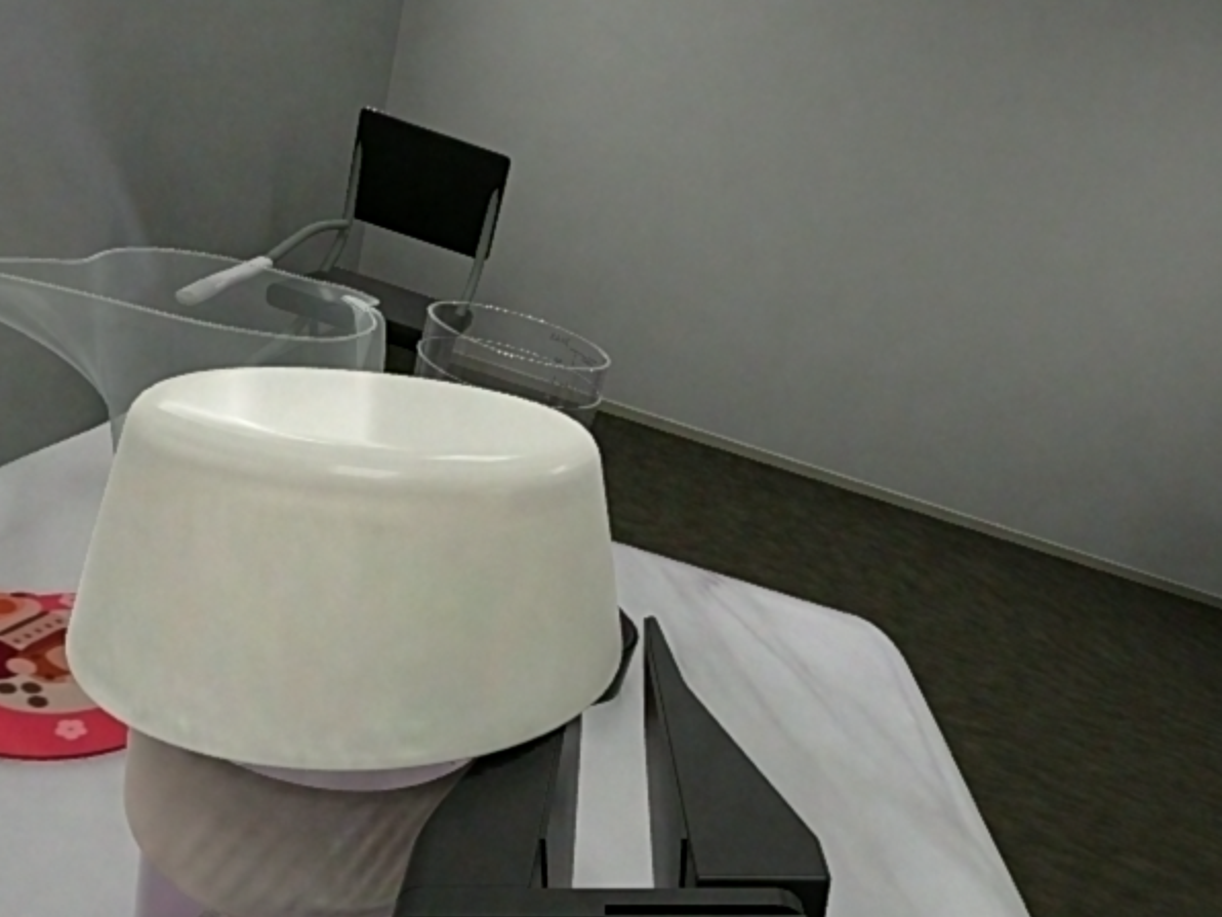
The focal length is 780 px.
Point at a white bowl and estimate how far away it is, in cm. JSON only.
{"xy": [333, 540], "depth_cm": 12.3}
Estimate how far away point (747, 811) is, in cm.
12.9
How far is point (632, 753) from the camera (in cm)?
42.3
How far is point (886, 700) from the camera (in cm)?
55.9
